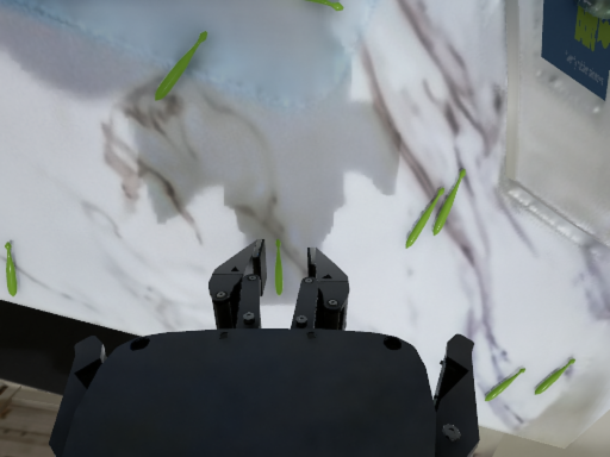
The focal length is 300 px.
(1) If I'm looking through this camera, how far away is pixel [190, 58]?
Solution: 15.9 cm.
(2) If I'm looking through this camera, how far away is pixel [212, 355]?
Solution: 7.1 cm.
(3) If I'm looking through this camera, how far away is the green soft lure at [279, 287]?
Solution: 21.4 cm.
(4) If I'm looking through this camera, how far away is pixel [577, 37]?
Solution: 14.2 cm.
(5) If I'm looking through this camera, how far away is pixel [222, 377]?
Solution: 6.6 cm.
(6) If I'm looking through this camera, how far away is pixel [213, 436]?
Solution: 5.4 cm.
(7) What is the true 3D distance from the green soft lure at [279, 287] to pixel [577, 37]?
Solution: 21.0 cm.
